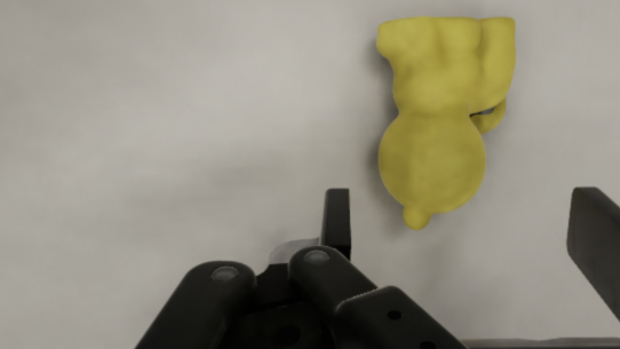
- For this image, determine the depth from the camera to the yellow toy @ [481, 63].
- Approx. 235 millimeters.
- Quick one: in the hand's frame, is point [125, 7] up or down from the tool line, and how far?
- 53 millimeters up.
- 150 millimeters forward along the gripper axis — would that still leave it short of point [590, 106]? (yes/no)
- No.
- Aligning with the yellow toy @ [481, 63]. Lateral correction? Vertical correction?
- 23 millimeters right and 30 millimeters up.
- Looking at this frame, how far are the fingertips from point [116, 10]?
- Approx. 152 millimeters.
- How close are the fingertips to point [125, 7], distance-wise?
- Approx. 150 millimeters.
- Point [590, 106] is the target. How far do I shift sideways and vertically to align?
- 90 millimeters right and 0 millimeters up.
